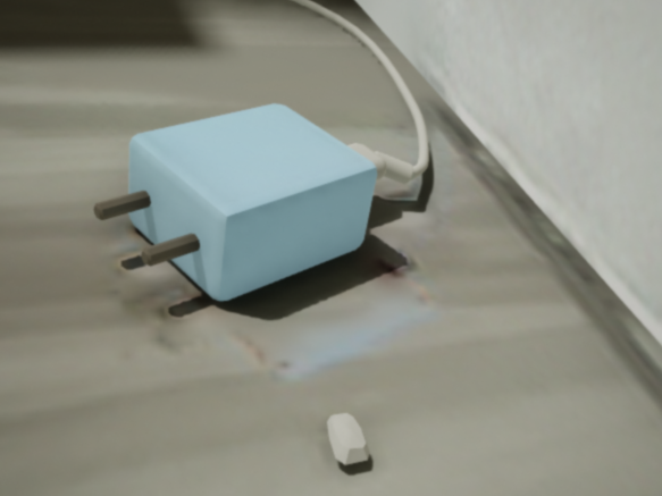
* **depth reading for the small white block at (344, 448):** 16 cm
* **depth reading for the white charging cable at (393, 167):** 23 cm
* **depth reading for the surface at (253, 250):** 19 cm
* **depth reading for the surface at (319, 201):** 20 cm
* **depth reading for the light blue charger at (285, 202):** 19 cm
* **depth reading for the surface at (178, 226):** 19 cm
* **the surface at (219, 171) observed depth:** 19 cm
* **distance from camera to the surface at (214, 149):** 20 cm
